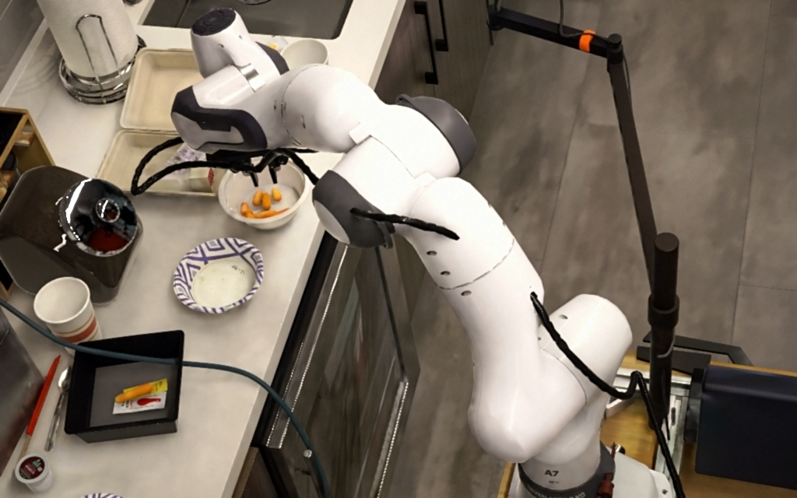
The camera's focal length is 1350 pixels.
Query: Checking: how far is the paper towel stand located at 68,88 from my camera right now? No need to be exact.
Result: 2.5 m
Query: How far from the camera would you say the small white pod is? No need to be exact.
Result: 2.0 m
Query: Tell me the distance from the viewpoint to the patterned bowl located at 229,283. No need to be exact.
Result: 2.2 m
